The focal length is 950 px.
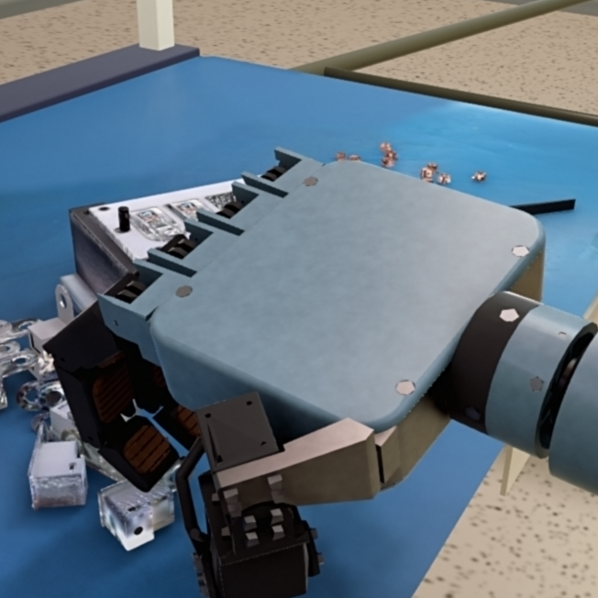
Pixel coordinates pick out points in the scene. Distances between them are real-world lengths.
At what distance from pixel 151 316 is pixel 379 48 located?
100.1 cm

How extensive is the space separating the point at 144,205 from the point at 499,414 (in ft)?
1.108

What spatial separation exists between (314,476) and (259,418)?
21 millimetres

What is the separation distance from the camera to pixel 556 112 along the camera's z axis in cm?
102.7

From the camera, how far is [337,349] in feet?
0.891

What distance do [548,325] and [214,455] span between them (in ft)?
0.322

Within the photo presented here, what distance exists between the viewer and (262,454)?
238mm

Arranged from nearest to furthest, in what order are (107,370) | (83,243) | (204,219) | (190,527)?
(190,527)
(204,219)
(107,370)
(83,243)

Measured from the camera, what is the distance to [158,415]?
39.8 centimetres

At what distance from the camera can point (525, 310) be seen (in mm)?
266

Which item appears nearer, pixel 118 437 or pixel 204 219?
pixel 204 219

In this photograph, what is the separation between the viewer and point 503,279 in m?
0.285

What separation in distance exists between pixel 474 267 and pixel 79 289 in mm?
319

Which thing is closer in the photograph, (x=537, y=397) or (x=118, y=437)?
(x=537, y=397)

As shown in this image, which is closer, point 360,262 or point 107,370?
point 360,262

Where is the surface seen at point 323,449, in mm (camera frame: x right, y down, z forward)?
(6, 38, 237)

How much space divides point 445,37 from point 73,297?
3.016ft

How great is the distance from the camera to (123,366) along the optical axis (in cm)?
36.5

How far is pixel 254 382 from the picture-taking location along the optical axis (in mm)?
267

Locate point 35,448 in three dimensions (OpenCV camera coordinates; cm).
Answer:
(-11.3, 6.5, 41.2)

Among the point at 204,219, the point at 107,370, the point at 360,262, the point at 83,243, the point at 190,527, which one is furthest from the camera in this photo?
the point at 83,243

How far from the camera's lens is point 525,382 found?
10.00 inches

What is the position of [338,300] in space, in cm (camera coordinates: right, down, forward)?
(1.2, 0.0, 28.7)
